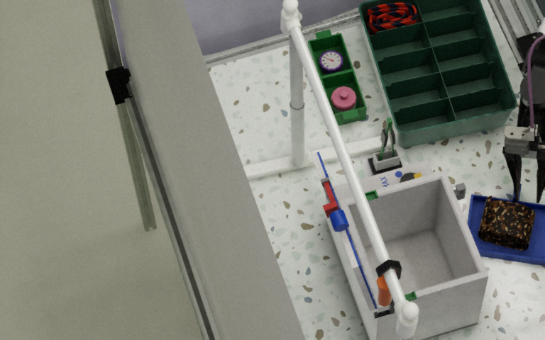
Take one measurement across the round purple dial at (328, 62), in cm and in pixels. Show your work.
Actual span ≈ 4.6 cm
Edges: (319, 62), (342, 62)
Apparent span = 342 − 319 = 23 px
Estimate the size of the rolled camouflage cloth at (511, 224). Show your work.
Actual span ≈ 9.4 cm
Edges: (481, 217), (532, 229)
Apparent span = √((532 − 481)² + (229 − 217)²) = 52 px
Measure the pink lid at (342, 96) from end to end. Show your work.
Actual span ≈ 4.6 cm
Edges: (332, 94), (355, 100)
Apparent span = √((355 − 332)² + (100 − 94)²) = 24 px
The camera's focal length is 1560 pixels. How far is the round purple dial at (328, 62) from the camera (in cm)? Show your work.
Distance from the camera = focal length × actual span ÷ apparent span = 1560 × 4.6 ÷ 23 = 312.0 cm
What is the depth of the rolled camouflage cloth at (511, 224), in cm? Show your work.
Distance from the camera = focal length × actual span ÷ apparent span = 1560 × 9.4 ÷ 52 = 282.0 cm
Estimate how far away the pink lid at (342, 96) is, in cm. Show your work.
Distance from the camera = focal length × actual span ÷ apparent span = 1560 × 4.6 ÷ 24 = 299.0 cm
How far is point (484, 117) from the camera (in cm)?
292.9
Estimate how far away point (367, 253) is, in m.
2.871
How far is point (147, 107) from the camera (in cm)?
289.2
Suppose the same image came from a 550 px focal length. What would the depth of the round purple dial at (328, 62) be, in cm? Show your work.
Distance from the camera = focal length × actual span ÷ apparent span = 550 × 4.6 ÷ 23 = 110.0 cm
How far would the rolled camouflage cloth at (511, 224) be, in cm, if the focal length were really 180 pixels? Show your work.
Distance from the camera = focal length × actual span ÷ apparent span = 180 × 9.4 ÷ 52 = 32.5 cm
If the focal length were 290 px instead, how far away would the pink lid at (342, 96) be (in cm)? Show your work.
Distance from the camera = focal length × actual span ÷ apparent span = 290 × 4.6 ÷ 24 = 55.6 cm
